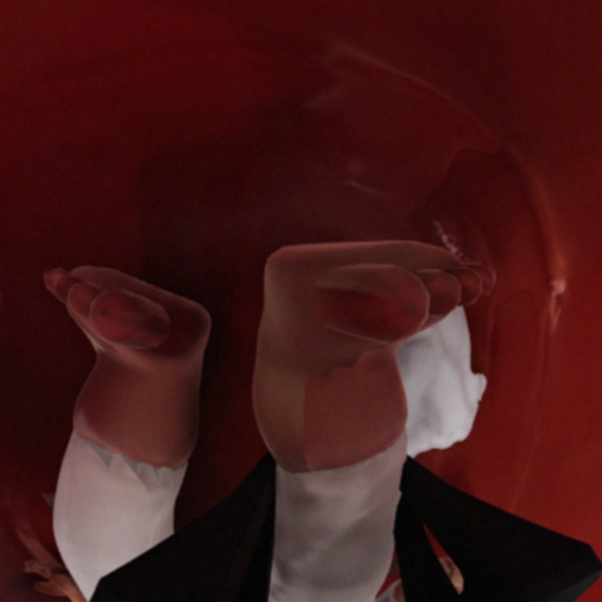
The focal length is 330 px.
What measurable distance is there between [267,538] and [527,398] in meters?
0.153

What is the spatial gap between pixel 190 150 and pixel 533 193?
13.5cm

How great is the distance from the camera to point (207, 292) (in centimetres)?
12.4

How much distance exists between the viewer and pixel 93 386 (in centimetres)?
8.7

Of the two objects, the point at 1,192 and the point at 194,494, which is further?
the point at 194,494

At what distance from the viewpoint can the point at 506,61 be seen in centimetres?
6.5

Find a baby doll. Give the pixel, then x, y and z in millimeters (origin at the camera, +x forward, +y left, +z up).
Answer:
[362,316], at (41, -8, -2)

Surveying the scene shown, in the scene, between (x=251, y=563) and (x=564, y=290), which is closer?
(x=251, y=563)

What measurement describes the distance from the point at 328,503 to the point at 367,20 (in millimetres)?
129

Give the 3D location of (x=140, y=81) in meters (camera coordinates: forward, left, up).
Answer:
(0.071, 0.045, 0.061)

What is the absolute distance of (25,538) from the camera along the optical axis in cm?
12.0

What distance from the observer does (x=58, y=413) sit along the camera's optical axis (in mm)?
116

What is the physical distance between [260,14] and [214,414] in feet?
0.478

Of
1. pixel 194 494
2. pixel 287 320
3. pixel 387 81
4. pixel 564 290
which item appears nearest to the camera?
pixel 287 320

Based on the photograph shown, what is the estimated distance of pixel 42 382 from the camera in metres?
0.111

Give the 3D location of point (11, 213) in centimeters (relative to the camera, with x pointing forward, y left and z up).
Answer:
(9.0, 11.1, 3.3)

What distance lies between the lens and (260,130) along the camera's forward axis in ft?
0.336

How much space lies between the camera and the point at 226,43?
0.068m
